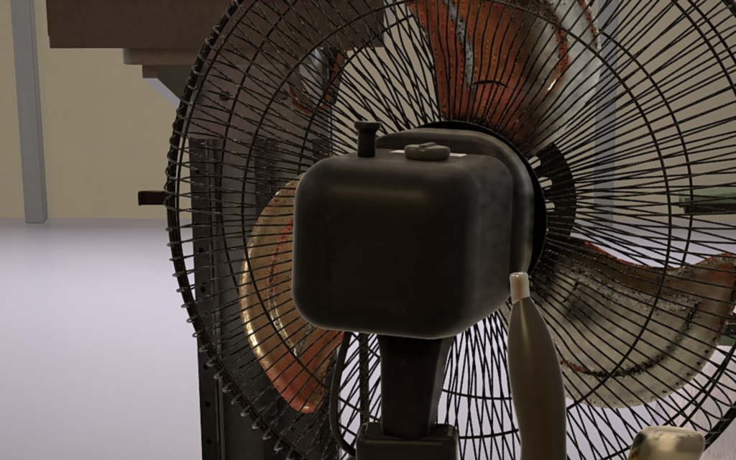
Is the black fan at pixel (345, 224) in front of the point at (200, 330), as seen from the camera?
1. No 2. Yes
2
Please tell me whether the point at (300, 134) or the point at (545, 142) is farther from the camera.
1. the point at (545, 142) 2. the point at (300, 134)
2
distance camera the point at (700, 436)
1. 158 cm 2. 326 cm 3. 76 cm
3
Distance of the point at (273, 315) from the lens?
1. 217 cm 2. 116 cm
2
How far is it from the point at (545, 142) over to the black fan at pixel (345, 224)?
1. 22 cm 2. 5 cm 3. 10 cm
1
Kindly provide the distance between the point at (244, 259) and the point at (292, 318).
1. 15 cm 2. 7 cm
2
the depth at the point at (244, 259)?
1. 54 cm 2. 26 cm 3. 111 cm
3
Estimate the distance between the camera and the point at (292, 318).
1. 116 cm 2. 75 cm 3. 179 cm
1
